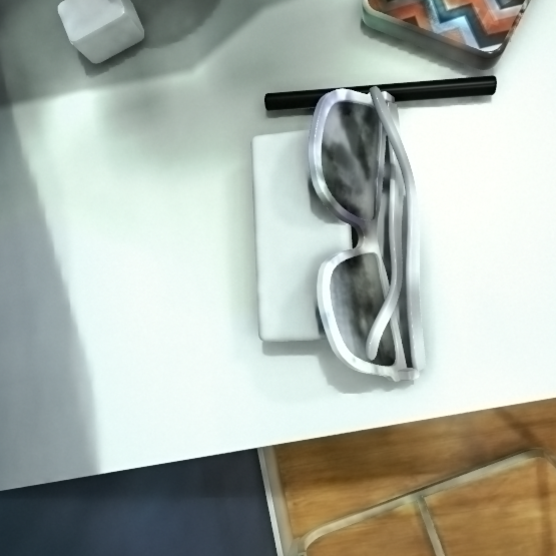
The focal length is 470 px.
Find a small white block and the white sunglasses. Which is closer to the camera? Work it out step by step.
Small white block: at (105, 25), depth ≈ 27.5 cm
White sunglasses: at (356, 172), depth ≈ 24.4 cm
Depths: 24.4 < 27.5
Closer to the camera: white sunglasses
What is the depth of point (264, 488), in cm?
90.2
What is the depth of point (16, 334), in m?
0.298
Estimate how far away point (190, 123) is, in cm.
28.8
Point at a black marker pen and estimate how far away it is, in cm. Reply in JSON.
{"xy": [479, 89], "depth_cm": 25.0}
